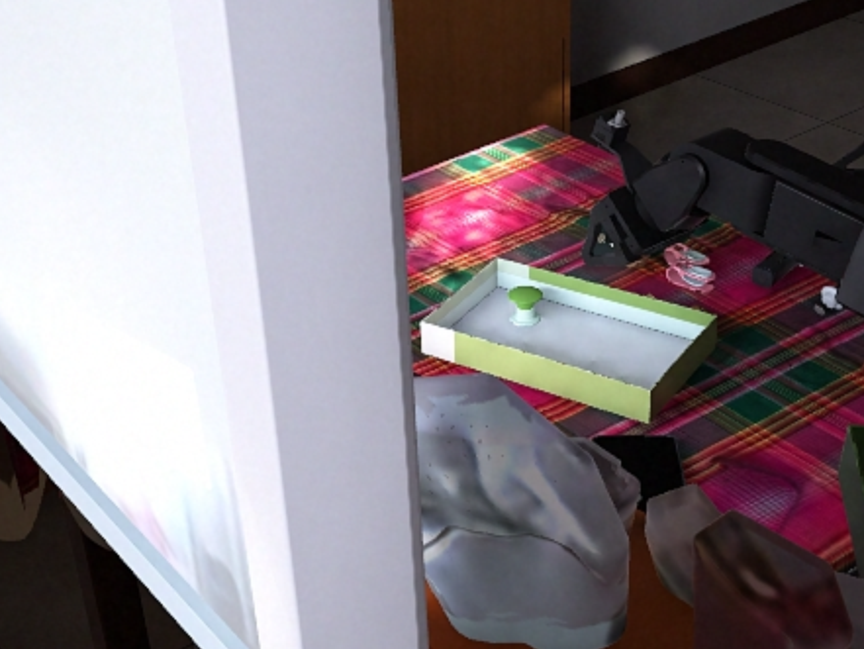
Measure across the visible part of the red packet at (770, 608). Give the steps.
Actual span ≈ 7.8 cm
Opposite edges: (693, 583), (852, 636)
Span in the image = sqrt((852 - 693)^2 + (636 - 583)^2) = 168 px
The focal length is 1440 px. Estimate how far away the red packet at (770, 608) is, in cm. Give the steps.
Depth = focal length * actual span / span in the image = 1440 * 7.8 / 168 = 66.9 cm
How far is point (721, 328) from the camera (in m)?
1.456
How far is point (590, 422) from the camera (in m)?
1.339
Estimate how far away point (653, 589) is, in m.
0.812
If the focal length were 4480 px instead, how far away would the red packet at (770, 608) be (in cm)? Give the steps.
Depth = focal length * actual span / span in the image = 4480 * 7.8 / 168 = 208.0 cm
